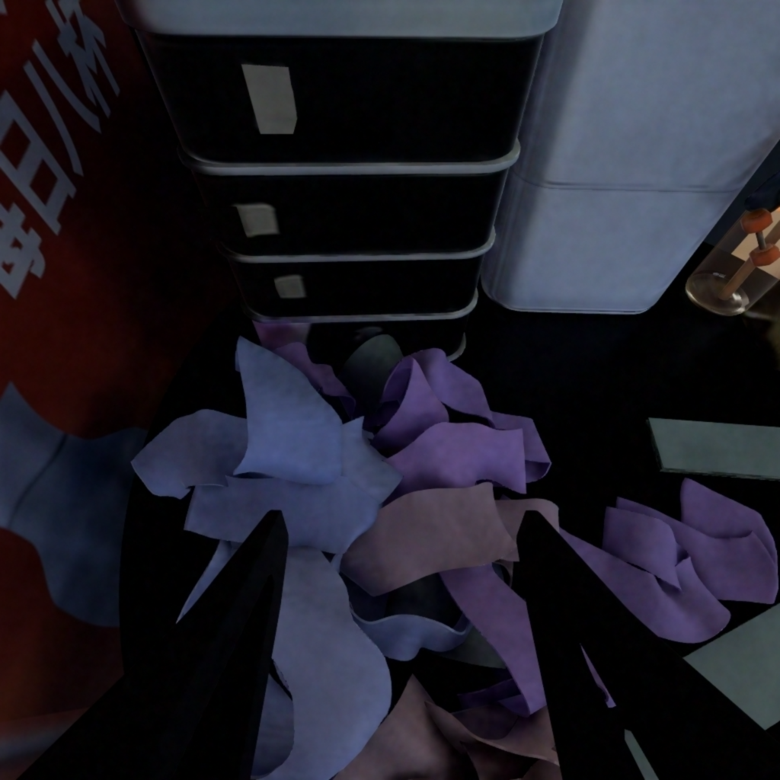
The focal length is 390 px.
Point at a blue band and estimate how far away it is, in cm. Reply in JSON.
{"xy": [305, 430], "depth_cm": 23.2}
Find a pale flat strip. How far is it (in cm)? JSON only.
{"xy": [714, 447], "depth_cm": 35.3}
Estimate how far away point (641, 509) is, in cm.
32.3
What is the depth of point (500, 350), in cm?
42.4
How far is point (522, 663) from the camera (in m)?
0.215
